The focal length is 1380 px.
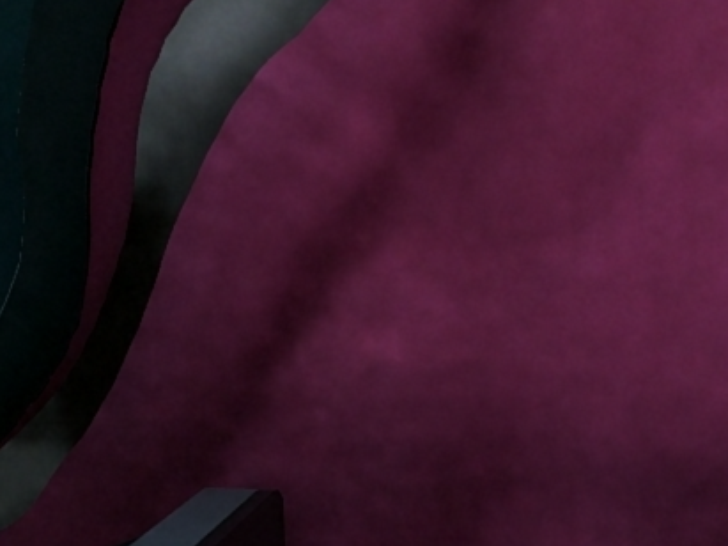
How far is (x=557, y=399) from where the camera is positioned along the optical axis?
114mm

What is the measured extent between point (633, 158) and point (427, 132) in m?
0.024

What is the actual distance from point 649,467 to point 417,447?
0.071ft

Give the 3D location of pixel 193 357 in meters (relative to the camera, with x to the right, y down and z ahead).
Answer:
(-0.015, 0.008, 0.128)

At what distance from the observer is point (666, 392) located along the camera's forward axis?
109 millimetres

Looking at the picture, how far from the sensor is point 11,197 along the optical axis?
12.9 centimetres

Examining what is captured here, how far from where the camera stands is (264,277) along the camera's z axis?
0.128 m

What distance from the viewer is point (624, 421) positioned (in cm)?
11.1

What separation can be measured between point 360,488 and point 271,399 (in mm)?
12

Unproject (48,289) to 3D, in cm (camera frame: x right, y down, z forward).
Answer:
(-2.5, 0.1, 11.1)

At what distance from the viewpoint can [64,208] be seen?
0.357 ft

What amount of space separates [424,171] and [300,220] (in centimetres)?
1.3

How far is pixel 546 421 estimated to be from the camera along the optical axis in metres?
0.115

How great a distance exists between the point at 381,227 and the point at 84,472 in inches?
1.42

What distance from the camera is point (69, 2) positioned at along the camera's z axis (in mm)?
100

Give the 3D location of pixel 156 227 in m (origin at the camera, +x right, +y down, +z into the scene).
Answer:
(-0.022, -0.005, 0.148)

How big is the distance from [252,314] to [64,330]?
21 mm

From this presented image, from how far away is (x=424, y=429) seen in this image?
121 millimetres
